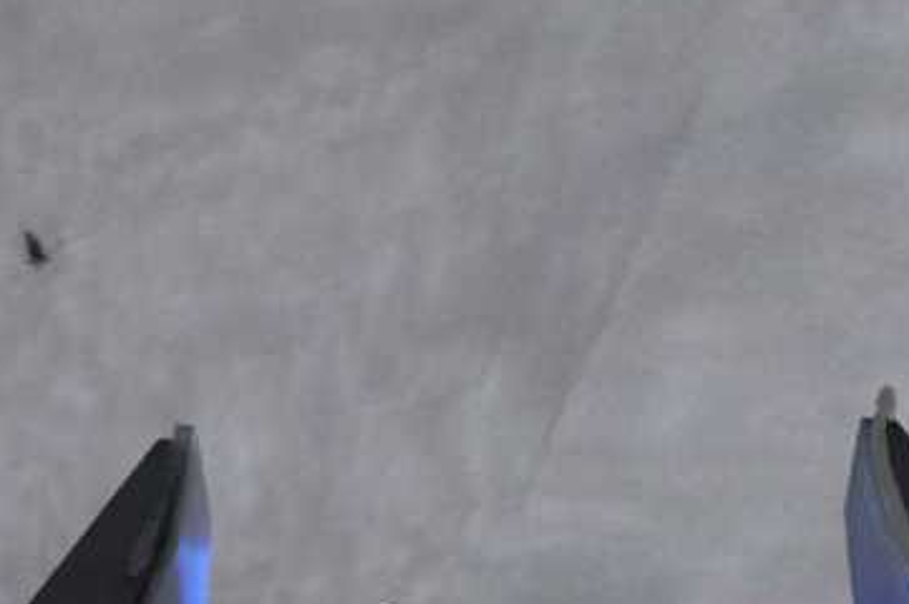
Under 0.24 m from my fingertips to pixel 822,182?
Yep.
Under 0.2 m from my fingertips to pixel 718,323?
Yep.
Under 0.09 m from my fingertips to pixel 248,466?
Nope.
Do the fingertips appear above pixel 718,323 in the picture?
Nope.
